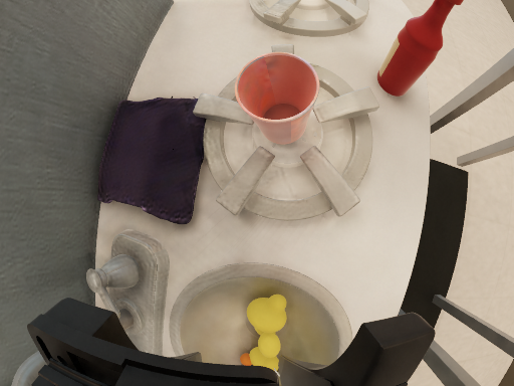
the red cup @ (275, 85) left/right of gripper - right
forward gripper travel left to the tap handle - 0.034 meters
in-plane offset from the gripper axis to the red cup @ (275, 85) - right by 0.025 meters / up by 0.180 meters
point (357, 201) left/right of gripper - right
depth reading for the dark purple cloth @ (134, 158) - 0.179 meters
